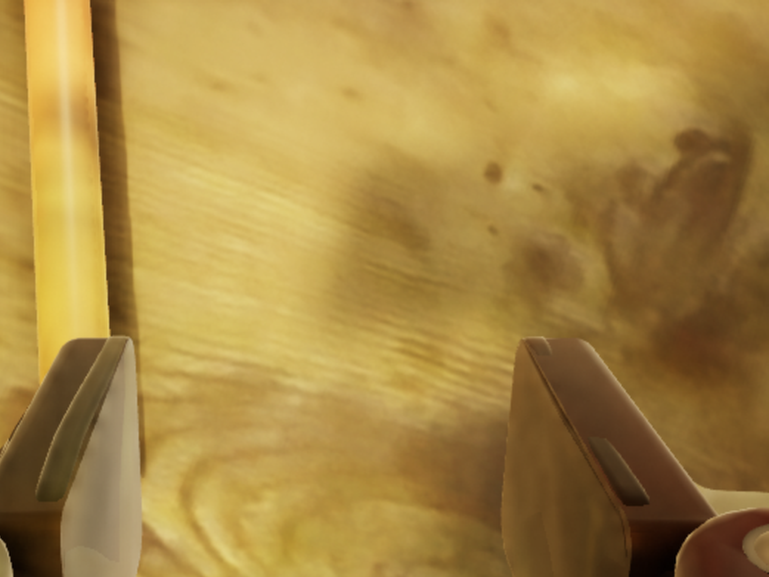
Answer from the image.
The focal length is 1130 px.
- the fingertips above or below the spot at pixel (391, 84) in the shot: below
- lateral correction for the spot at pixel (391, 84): right
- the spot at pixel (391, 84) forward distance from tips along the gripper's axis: 126 mm
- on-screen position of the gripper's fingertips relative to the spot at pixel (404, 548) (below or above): above
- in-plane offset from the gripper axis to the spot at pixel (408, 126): right 18 mm; up 12 mm
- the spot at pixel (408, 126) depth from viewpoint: 216 mm
